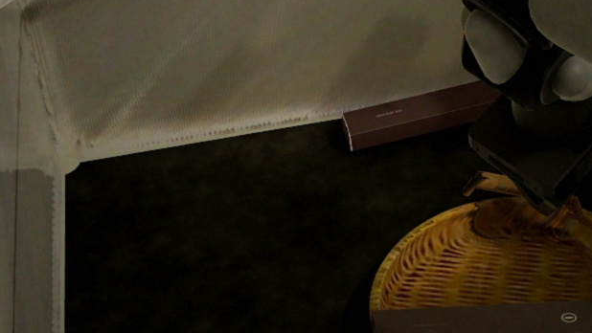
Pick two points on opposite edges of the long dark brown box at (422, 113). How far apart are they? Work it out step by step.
Physical span ≈ 3.5 cm
Endpoints: (417, 94), (427, 132)
Span in the image = √((427 - 417)² + (132 - 94)²) = 39 px
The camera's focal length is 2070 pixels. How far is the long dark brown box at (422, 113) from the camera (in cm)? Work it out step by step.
Distance = focal length × physical span / span in the image = 2070 × 3.5 / 39 = 185.8 cm
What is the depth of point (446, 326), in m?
1.519
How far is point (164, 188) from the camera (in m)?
1.721
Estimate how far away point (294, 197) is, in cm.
169.8
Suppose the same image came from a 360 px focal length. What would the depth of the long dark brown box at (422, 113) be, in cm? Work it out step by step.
Distance = focal length × physical span / span in the image = 360 × 3.5 / 39 = 32.3 cm
